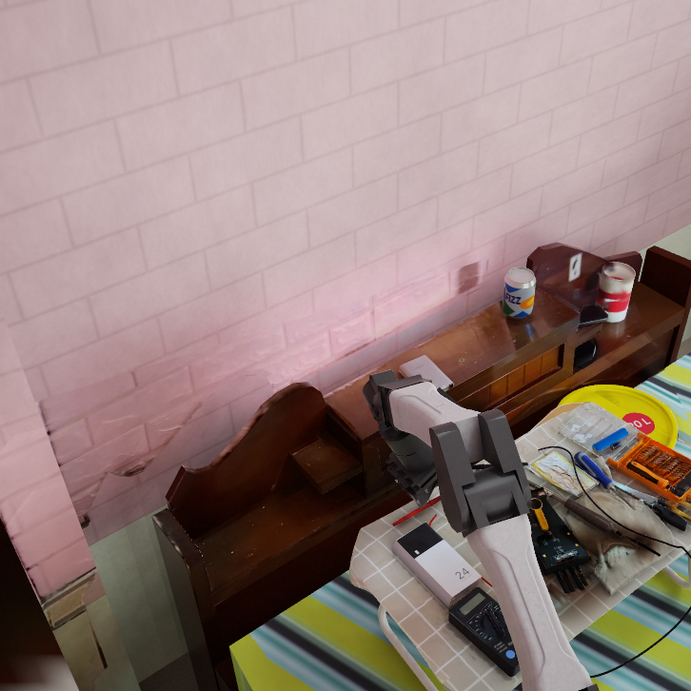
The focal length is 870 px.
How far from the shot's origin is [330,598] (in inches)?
61.99

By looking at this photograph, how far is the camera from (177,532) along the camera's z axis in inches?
59.11

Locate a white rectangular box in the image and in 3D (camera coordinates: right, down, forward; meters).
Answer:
(423,540), at (0.122, 0.306, 1.369)

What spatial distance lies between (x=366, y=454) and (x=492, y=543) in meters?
0.64

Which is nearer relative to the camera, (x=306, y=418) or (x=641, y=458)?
(x=641, y=458)

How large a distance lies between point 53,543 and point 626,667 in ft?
3.21

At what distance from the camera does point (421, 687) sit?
56.61 inches

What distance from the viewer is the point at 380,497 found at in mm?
1704

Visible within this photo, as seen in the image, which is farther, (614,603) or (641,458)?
(641,458)

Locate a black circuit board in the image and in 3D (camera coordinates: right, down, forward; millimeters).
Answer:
(557, 547), at (331, 316, 1359)

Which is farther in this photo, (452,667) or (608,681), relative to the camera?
(608,681)

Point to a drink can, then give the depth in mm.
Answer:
[512,297], 1773 mm

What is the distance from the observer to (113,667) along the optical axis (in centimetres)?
171.4

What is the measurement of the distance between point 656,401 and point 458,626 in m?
0.87

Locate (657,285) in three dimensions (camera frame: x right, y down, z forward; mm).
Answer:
(769, -149, 2142)

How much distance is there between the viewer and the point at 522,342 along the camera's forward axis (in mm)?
1753

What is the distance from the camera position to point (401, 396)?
1.17 meters

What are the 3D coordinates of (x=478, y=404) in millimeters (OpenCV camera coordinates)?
(271, 120, 1778)

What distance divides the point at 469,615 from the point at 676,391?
3.062 ft

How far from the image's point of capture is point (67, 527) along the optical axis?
145.5 cm
